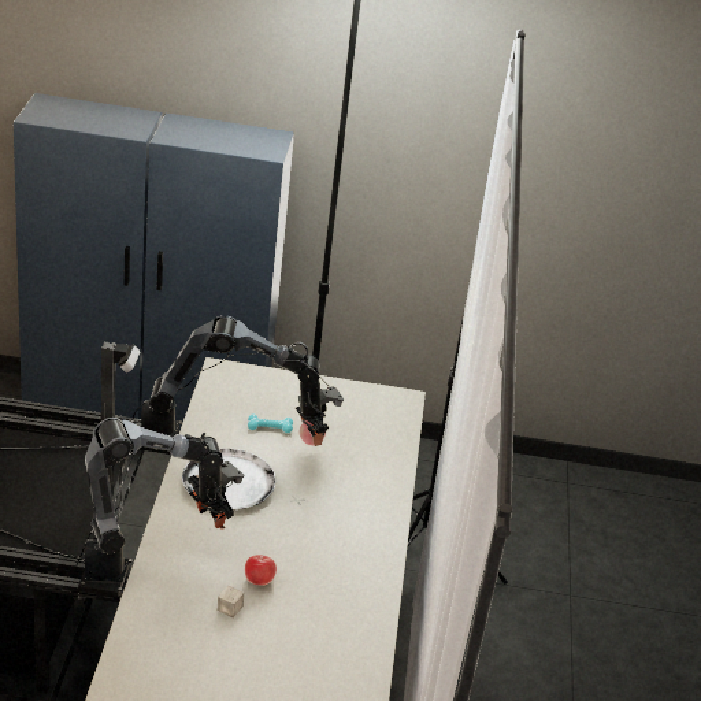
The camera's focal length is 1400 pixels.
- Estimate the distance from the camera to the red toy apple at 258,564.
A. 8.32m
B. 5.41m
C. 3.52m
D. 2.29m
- C
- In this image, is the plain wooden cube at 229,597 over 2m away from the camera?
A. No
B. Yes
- B
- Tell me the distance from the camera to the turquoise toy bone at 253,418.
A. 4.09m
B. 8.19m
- A
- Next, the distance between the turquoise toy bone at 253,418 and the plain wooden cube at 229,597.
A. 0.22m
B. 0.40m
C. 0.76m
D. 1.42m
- C
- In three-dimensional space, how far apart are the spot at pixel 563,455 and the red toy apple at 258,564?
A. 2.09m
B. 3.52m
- A
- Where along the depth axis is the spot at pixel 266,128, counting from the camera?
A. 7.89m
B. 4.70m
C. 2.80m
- B
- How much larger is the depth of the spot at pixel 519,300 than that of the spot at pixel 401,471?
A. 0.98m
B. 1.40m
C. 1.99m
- A
